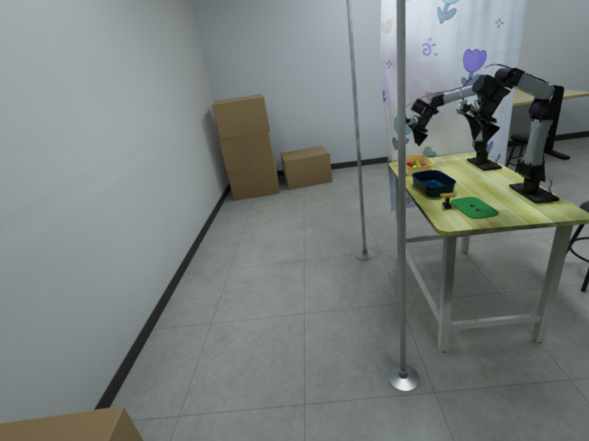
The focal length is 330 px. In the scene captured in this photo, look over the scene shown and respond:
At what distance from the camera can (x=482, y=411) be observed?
1381mm

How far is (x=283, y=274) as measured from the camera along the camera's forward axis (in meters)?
2.492

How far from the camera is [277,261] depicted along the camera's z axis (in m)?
2.663

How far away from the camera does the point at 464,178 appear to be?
1755mm

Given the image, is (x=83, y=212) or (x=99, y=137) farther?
(x=99, y=137)

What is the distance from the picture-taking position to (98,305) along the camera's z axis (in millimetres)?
1718

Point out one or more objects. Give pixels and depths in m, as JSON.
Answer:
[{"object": "flat green slab", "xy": [476, 207], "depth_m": 1.439}, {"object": "dark blue storage box", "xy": [437, 179], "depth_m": 1.767}]

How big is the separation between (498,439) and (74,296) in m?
1.915

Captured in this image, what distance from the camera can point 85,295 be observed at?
1638mm

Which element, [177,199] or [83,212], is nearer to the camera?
[83,212]

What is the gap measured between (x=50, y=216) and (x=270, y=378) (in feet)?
4.192

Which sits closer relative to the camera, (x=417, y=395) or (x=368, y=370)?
(x=417, y=395)

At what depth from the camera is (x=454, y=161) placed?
201.8 cm

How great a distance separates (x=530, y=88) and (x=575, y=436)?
136.5cm

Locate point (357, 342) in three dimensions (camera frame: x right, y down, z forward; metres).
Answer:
(0.353, 0.674, 1.813)

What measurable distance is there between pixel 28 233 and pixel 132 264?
2.339ft

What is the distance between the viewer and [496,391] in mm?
1445

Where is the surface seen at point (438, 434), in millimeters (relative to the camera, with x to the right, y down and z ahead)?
(588, 873, 1334)
